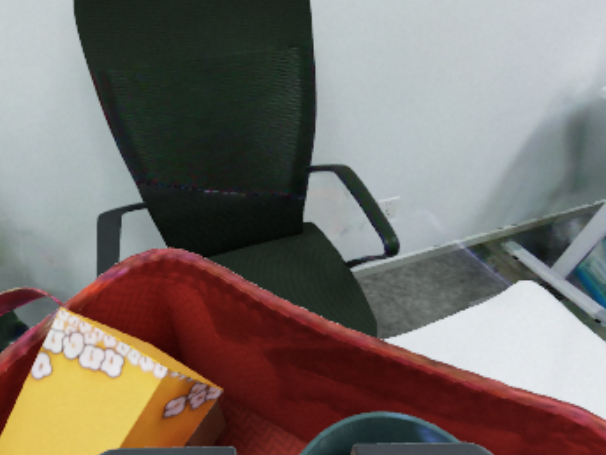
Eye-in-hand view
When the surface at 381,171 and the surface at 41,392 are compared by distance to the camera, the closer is the surface at 41,392.
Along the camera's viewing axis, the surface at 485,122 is 1.319m out.
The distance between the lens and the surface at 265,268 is 0.924m.
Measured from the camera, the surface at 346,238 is 1.369m away.
